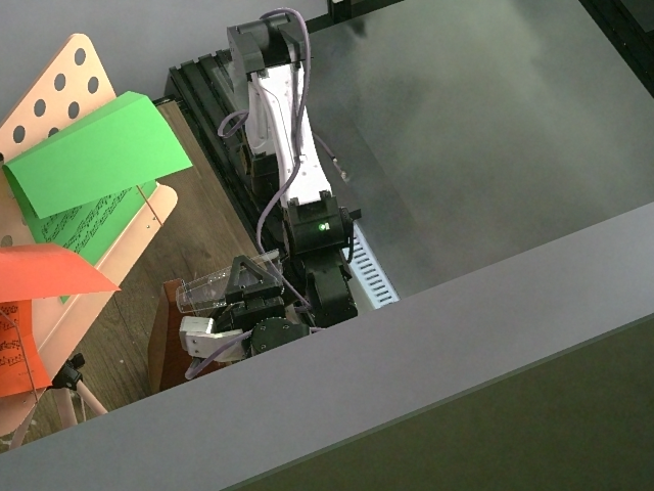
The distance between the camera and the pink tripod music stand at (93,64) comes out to 2.41 metres.
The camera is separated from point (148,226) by 2.51 metres.
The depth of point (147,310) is 3.00 metres.
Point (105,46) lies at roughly 3.21 metres from the camera.
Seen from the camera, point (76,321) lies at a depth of 2.42 metres.
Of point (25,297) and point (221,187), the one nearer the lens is point (25,297).
